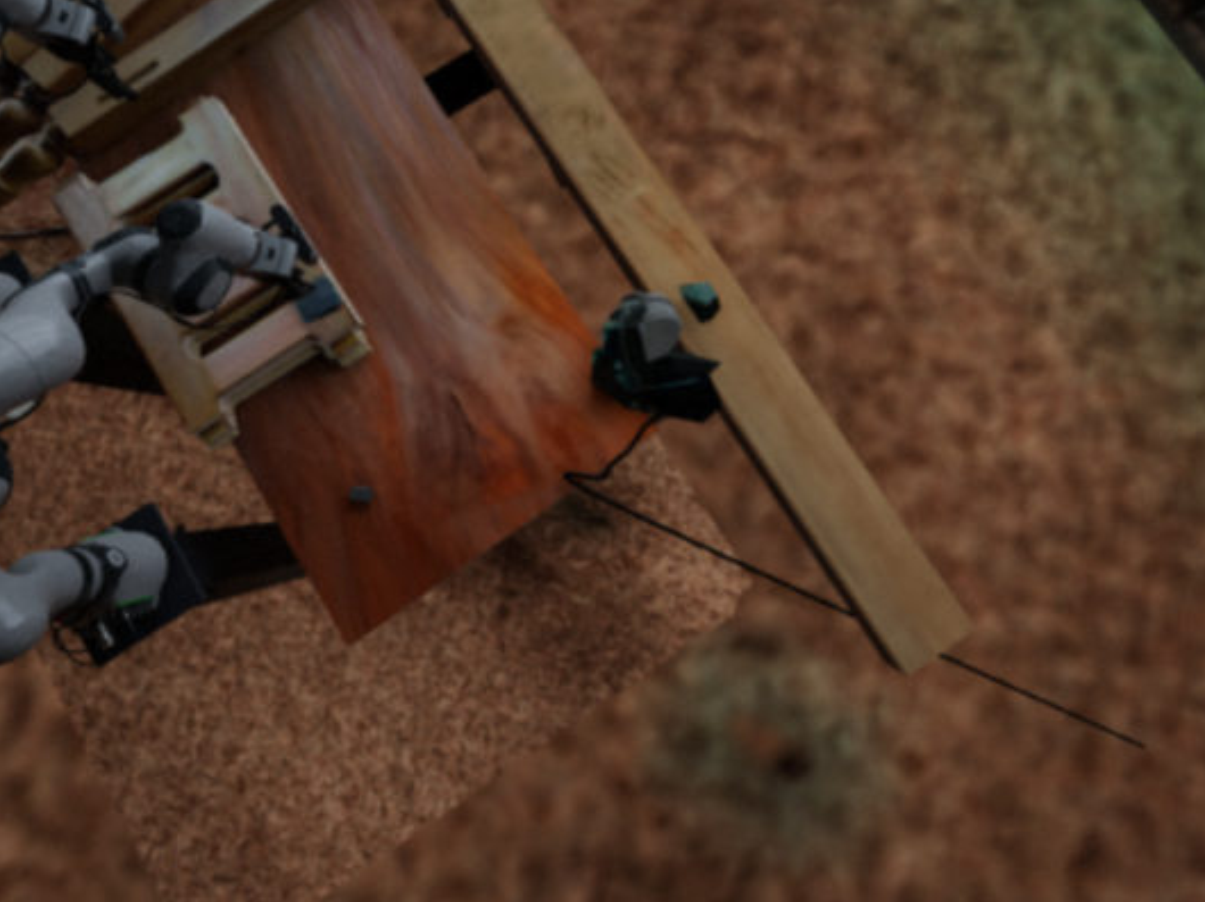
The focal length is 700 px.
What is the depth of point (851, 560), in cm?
140.5
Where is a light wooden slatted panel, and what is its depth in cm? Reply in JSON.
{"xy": [287, 364], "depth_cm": 145.1}
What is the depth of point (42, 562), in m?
1.155
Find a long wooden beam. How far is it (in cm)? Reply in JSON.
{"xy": [835, 519], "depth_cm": 141.5}
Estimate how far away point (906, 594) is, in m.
1.396
